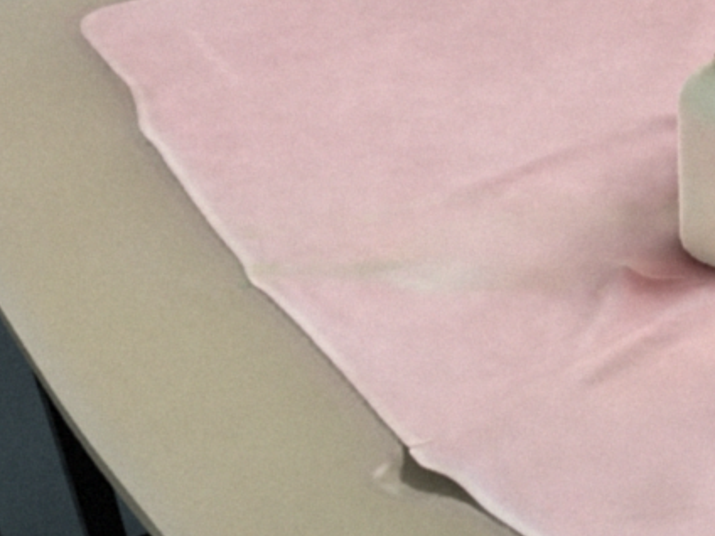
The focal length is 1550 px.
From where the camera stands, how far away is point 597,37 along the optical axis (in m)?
1.230

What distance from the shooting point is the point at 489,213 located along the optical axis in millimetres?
1053

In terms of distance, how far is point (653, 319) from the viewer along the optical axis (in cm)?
93.6

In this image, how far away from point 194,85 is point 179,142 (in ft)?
0.265

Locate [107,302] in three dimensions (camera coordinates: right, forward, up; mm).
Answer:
(-163, 1024, -23)

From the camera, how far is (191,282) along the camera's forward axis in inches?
40.62

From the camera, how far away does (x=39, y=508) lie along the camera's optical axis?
177.9 cm

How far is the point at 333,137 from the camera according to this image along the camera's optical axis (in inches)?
45.48

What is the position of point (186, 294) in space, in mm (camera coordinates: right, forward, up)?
(-111, 1022, -17)

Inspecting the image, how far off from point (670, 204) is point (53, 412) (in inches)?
26.98

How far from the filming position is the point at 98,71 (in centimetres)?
127.0

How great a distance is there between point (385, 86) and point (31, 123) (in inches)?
10.84

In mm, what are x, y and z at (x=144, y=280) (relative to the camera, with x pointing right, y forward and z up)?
(-141, 1039, -8)

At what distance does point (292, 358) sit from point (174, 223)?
0.603 ft

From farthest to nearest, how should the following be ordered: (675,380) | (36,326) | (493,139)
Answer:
(493,139), (36,326), (675,380)

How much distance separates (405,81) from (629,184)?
227 millimetres

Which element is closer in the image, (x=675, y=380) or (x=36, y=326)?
(x=675, y=380)

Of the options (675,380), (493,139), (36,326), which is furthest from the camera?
(493,139)

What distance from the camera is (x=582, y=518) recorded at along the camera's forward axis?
0.814 meters

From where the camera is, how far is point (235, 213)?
108.9cm

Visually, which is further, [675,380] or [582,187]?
[582,187]

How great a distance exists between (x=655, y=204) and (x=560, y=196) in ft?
0.214

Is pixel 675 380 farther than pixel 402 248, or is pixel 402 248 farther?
pixel 402 248
